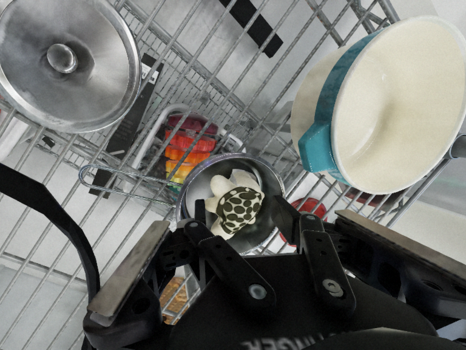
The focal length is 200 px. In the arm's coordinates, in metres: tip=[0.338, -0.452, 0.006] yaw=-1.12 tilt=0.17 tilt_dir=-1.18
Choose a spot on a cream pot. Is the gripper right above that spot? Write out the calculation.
Cream pot: pixel (417, 68)
Going straight down, the gripper lands at: (227, 195)
Offset right in the image ≈ 0.166 m
Offset up in the image ≈ 0.106 m
Image right, in the arm's axes = (cos(yaw), sin(yaw)) = (cos(-1.12), sin(-1.12)) = (0.436, -0.900)
Image up, in the arm's axes = (-sin(yaw), cos(yaw)) = (0.900, 0.436)
Move = offset right · image right + offset up · image up = 0.166 · (0.436, -0.900) + 0.106 · (0.900, 0.436) = (0.168, -0.103) m
Goal = tip + move = (0.338, -0.452) + (0.168, -0.103) = (0.506, -0.555) m
Length of the move = √(0.168² + (-0.103)²) = 0.197 m
Lined up (within 0.02 m)? 0.197 ≥ 0.02, so no
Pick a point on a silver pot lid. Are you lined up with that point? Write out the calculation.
Silver pot lid: pixel (96, 65)
Going straight down, the gripper lands at: (227, 195)
Offset right in the image ≈ -0.097 m
Offset up in the image ≈ 0.110 m
Image right, in the arm's axes = (cos(yaw), sin(yaw)) = (cos(-1.12), sin(-1.12)) = (0.436, -0.900)
Image up, in the arm's axes = (-sin(yaw), cos(yaw)) = (0.900, 0.436)
Move = offset right · image right + offset up · image up = -0.097 · (0.436, -0.900) + 0.110 · (0.900, 0.436) = (0.057, 0.135) m
Goal = tip + move = (0.338, -0.452) + (0.057, 0.135) = (0.395, -0.317) m
Length of the move = √(0.057² + 0.135²) = 0.147 m
Lined up (within 0.02 m)? 0.147 ≥ 0.02, so no
